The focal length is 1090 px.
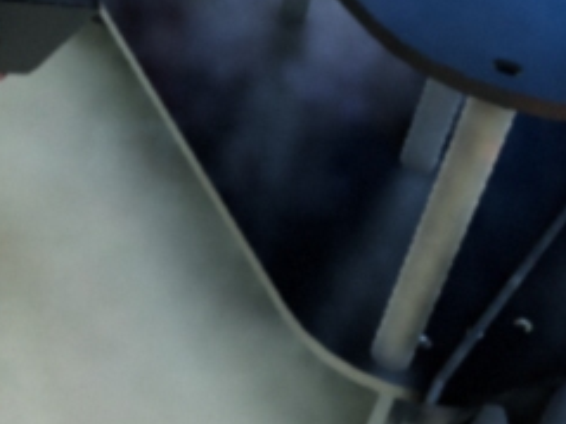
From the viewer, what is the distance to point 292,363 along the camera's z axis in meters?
0.737

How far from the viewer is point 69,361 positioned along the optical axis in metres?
0.691

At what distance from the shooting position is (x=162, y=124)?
92.4cm

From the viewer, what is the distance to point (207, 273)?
788mm

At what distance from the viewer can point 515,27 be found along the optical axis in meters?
0.494

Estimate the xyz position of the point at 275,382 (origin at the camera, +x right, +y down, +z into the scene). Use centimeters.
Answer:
(-0.6, 11.2, 72.0)

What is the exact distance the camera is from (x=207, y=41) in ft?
2.550

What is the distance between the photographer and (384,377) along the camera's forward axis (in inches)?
21.74

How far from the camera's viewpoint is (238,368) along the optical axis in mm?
722

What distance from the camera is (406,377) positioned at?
21.88 inches
